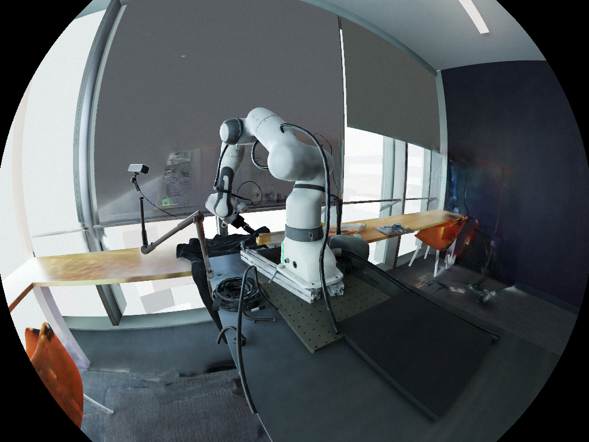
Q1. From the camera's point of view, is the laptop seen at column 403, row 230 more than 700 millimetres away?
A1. Yes.

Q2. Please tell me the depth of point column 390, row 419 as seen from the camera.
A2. It's about 198 millimetres away.

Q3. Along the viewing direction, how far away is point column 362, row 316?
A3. 464 millimetres from the camera.

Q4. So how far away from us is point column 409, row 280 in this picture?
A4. It's roughly 2146 millimetres from the lens.

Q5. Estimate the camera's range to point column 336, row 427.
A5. The depth is 203 millimetres.

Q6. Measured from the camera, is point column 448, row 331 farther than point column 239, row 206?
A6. No.

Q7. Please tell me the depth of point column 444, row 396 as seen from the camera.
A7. The depth is 197 millimetres.

